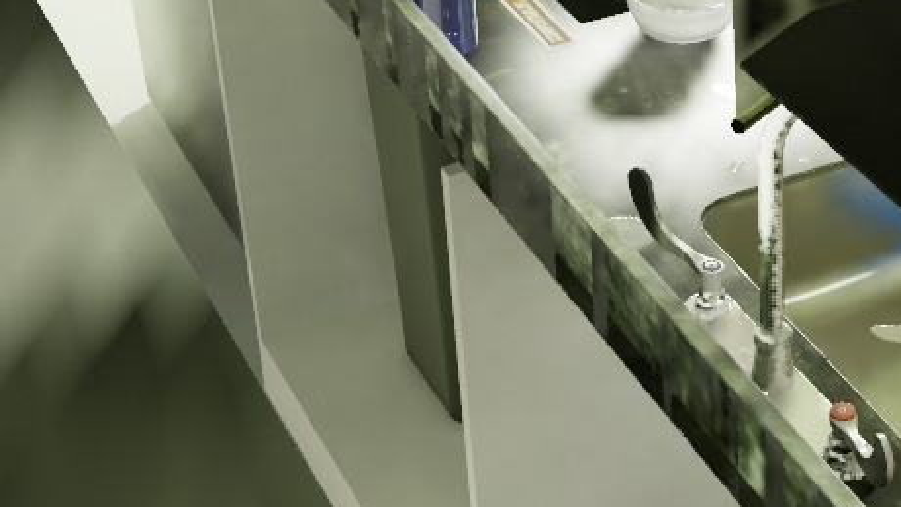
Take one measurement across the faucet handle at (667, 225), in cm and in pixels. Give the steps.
True span ≈ 12.1 cm
Edge pixels: (626, 176), (718, 287)
Apparent span = √((718 − 626)² + (287 − 176)²) = 144 px
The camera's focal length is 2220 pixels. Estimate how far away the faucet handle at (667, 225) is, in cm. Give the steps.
Distance from the camera = focal length × true span / apparent span = 2220 × 12.1 / 144 = 186.5 cm
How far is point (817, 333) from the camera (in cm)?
200.0
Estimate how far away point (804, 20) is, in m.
1.445
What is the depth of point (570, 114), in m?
2.064
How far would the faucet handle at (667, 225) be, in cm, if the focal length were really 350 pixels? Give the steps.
Distance from the camera = focal length × true span / apparent span = 350 × 12.1 / 144 = 29.4 cm
